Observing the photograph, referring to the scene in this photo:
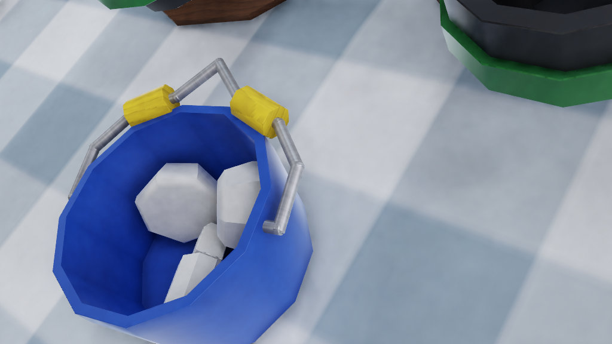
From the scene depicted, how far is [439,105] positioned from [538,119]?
0.037 meters

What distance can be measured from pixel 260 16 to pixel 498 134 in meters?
0.143

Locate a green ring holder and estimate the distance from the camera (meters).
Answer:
[584, 84], 0.128 meters

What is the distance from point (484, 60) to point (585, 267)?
77mm

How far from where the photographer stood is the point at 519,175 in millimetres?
200

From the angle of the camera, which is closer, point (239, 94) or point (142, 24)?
point (239, 94)

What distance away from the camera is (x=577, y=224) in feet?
0.602

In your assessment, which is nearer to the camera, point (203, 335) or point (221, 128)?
point (203, 335)

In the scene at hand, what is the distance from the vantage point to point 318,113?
0.822ft

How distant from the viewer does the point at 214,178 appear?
243 millimetres

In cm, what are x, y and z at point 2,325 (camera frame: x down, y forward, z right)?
(6.5, 25.5, -12.9)

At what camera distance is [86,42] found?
0.353 metres

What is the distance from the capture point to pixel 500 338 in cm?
17.4

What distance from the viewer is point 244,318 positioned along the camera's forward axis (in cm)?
19.1

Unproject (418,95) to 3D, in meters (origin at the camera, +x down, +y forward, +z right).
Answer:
(-0.030, 0.235, 0.044)

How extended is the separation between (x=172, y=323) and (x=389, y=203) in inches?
3.35

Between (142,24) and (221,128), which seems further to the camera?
(142,24)

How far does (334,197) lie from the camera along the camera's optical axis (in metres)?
0.224
